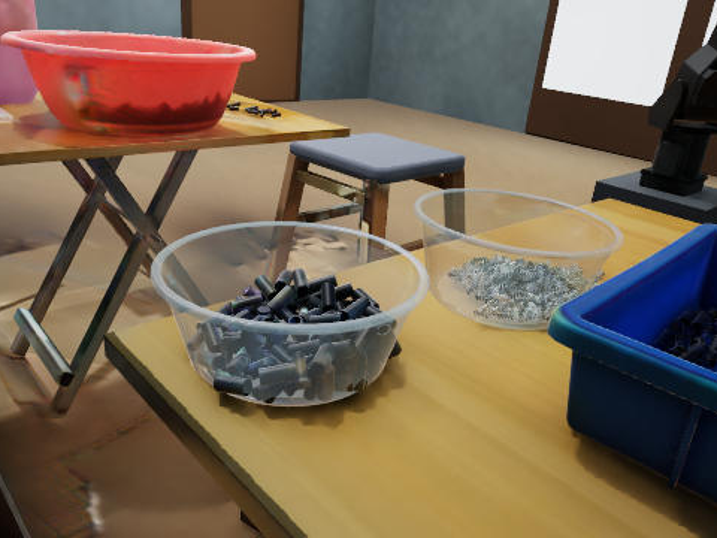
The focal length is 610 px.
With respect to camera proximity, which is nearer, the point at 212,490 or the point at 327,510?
the point at 327,510

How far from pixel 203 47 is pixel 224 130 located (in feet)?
0.613

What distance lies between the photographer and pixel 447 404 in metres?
0.313

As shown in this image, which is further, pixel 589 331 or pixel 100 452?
pixel 100 452

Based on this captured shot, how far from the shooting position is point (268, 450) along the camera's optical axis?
0.269m

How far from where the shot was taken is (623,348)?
255mm

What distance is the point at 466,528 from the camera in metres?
0.238

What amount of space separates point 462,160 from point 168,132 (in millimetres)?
820

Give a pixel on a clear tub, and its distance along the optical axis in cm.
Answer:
(360, 345), 28.5 cm

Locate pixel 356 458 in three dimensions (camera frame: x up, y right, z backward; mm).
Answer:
(-83, -1, -270)

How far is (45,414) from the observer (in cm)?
105.0

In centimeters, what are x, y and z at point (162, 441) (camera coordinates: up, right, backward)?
(-28.6, -32.5, -101.1)

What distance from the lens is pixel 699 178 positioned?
78.9 cm

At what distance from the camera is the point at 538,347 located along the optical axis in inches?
14.84

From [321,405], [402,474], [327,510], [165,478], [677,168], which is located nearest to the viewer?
[327,510]

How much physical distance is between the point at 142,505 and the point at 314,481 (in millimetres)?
737

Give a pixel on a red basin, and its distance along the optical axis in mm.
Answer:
(127, 91), 775 mm

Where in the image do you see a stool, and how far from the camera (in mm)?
(399, 156), 1418 mm

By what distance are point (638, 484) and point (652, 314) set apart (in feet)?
0.408

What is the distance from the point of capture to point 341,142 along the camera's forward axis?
1.507 m
